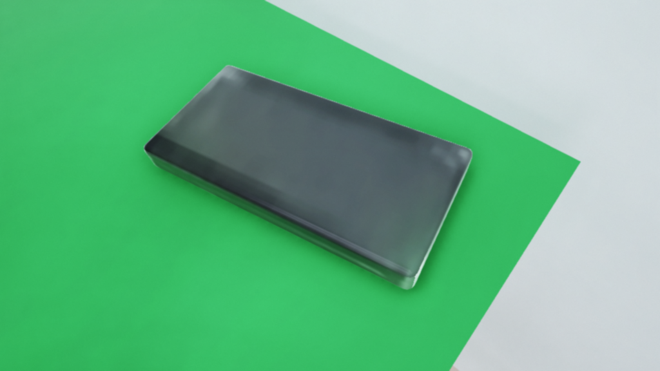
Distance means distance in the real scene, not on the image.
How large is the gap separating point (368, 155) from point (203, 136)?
92mm

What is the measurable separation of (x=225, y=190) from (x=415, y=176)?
95 mm

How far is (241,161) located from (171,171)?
0.151 ft

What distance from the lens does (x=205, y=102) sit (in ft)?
0.763

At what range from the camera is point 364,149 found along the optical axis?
0.204 m

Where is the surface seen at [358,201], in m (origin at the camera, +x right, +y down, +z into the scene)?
(0.014, 0.008, 0.186)

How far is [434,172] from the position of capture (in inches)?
7.58

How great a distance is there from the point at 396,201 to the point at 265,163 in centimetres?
7.0

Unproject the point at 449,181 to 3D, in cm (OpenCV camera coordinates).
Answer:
(5.8, -0.2, 18.9)

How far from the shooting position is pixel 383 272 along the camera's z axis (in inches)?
6.86

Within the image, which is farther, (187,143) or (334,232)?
(187,143)

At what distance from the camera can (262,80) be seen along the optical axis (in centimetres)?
24.0

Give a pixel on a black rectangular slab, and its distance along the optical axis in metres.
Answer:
[304,156], 0.204 metres

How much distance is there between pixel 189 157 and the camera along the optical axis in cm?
20.9

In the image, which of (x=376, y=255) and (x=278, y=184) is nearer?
(x=376, y=255)

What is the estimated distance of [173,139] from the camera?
0.217m

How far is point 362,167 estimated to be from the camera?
197 mm

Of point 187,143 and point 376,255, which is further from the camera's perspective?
point 187,143
